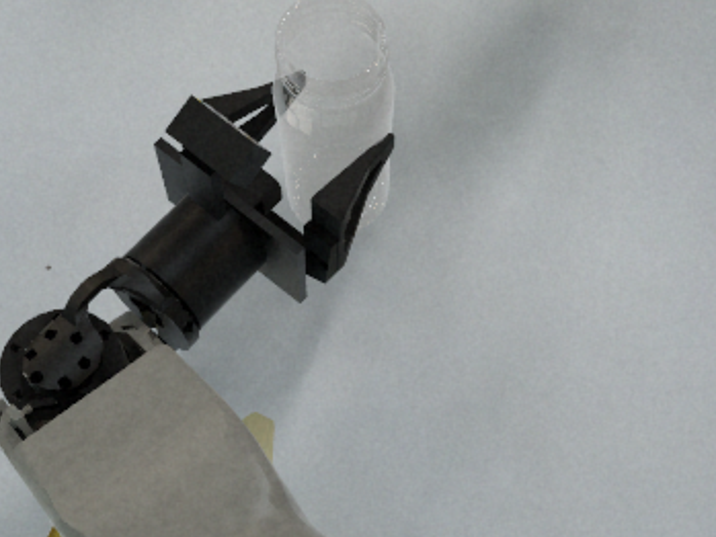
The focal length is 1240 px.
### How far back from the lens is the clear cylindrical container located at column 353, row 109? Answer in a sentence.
Along the camera's viewing axis, the clear cylindrical container located at column 353, row 109 is 652 mm out.

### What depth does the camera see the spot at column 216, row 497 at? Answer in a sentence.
The spot at column 216, row 497 has a depth from the camera of 532 mm.

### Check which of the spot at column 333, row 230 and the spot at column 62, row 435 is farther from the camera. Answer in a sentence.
Between the spot at column 333, row 230 and the spot at column 62, row 435, the more distant from the lens is the spot at column 333, row 230.

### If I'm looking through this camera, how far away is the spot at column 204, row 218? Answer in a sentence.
From where the picture was taken, the spot at column 204, row 218 is about 656 mm away.

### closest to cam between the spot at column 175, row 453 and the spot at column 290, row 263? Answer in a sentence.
The nearer to the camera, of the spot at column 175, row 453 and the spot at column 290, row 263, is the spot at column 175, row 453.

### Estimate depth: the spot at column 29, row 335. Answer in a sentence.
From the lens, the spot at column 29, row 335 is about 628 mm away.

